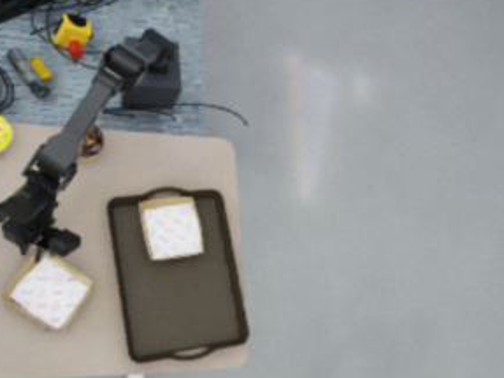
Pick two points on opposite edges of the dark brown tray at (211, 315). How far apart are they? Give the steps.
Real span: about 28.7 cm
Endpoints: (117, 282), (236, 264)
Span in pixels = sqrt((236 - 117)^2 + (282 - 264)^2) = 120 px
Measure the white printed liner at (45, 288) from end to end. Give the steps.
Real span: about 12.9 cm
Endpoints: (26, 274), (73, 310)
Span in pixels = sqrt((73 - 26)^2 + (310 - 274)^2) = 59 px
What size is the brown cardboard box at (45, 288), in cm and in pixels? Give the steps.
Real span: about 15.3 cm
Endpoints: (19, 271), (78, 310)
Span in pixels = sqrt((78 - 19)^2 + (310 - 271)^2) = 71 px
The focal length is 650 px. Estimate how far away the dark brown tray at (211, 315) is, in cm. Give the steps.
Depth = focal length * real span / span in pixels = 650 * 28.7 / 120 = 155.5 cm
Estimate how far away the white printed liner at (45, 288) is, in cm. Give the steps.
Depth = focal length * real span / span in pixels = 650 * 12.9 / 59 = 142.1 cm
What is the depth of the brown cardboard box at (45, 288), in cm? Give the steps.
Depth = focal length * real span / span in pixels = 650 * 15.3 / 71 = 140.1 cm
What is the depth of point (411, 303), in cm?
281.2
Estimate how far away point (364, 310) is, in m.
2.719
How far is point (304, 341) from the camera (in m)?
2.584
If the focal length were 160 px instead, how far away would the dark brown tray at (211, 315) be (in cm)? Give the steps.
Depth = focal length * real span / span in pixels = 160 * 28.7 / 120 = 38.3 cm
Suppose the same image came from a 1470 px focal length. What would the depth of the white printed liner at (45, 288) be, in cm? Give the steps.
Depth = focal length * real span / span in pixels = 1470 * 12.9 / 59 = 321.4 cm
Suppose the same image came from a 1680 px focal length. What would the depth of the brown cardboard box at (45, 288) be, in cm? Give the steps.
Depth = focal length * real span / span in pixels = 1680 * 15.3 / 71 = 362.0 cm
